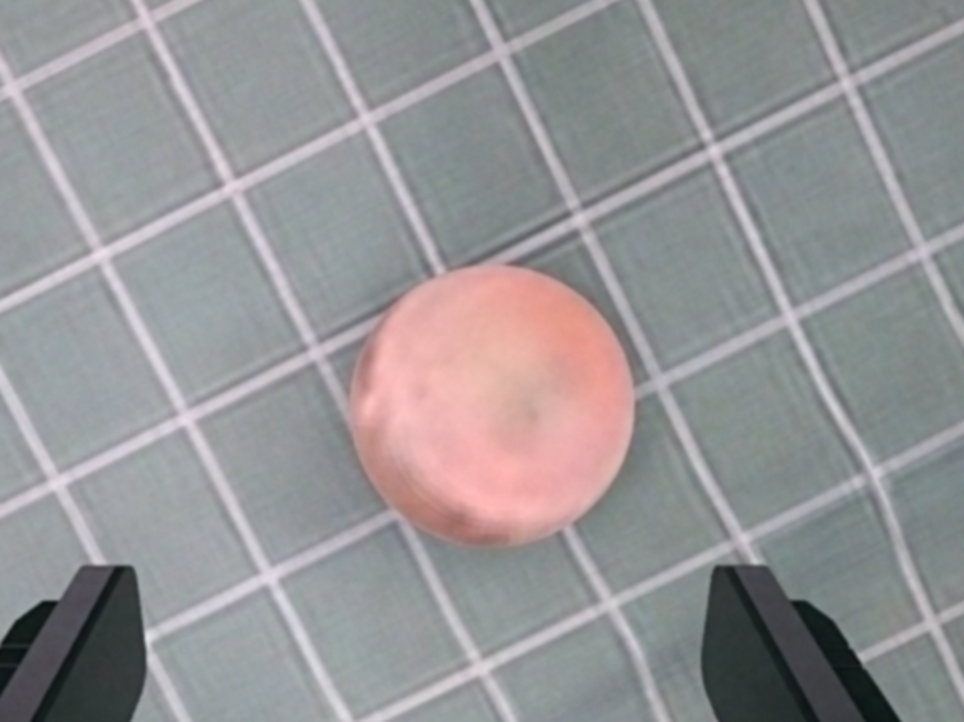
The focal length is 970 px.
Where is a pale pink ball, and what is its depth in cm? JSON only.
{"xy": [445, 398], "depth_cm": 19.4}
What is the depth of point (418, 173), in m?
0.25
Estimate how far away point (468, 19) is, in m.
0.25
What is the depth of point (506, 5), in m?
0.25
